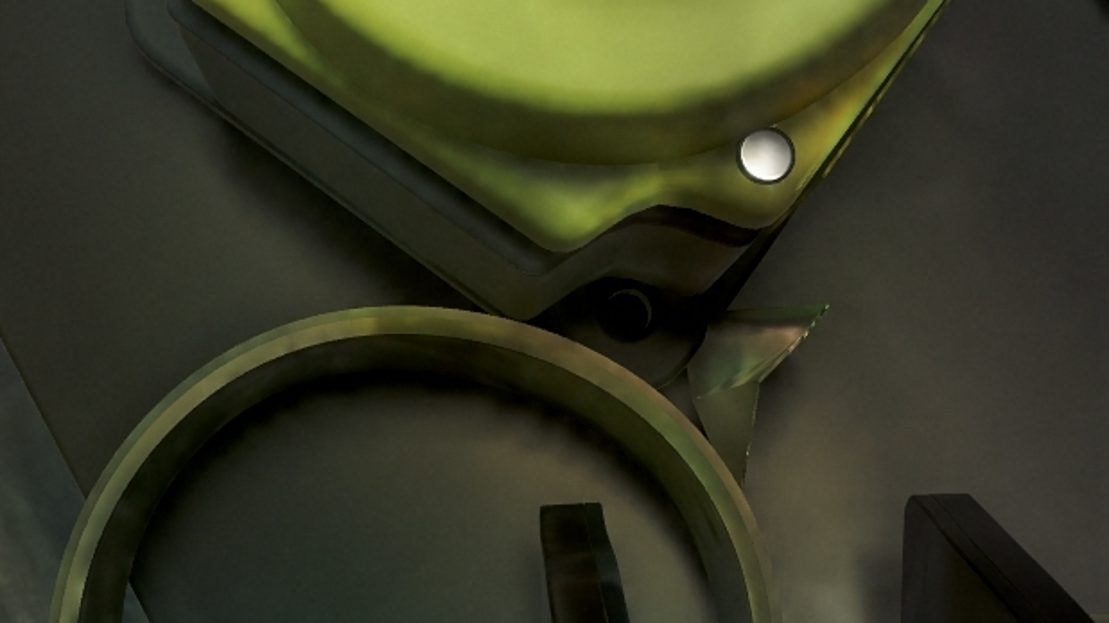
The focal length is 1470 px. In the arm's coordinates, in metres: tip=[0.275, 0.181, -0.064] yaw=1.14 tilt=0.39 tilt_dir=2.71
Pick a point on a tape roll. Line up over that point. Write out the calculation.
Tape roll: at (557, 383)
Going straight down, the gripper lands at: (720, 573)
Offset right in the image ≈ -0.021 m
Offset up in the image ≈ 0.024 m
Image right, in the arm's axes = (cos(yaw), sin(yaw)) = (cos(1.14), sin(1.14)) = (0.418, 0.909)
Image up, in the arm's axes = (-sin(yaw), cos(yaw)) = (-0.909, 0.418)
Move = offset right × image right + offset up × image up = -0.021 × (0.418, 0.909) + 0.024 × (-0.909, 0.418) = (-0.031, -0.009) m
Goal = tip + move = (0.275, 0.181) + (-0.031, -0.009) = (0.244, 0.172) m
Distance to move = √((-0.031)² + (-0.009)²) = 0.032 m
Lined up already (within 0.02 m)? 0.032 ≥ 0.02, so no
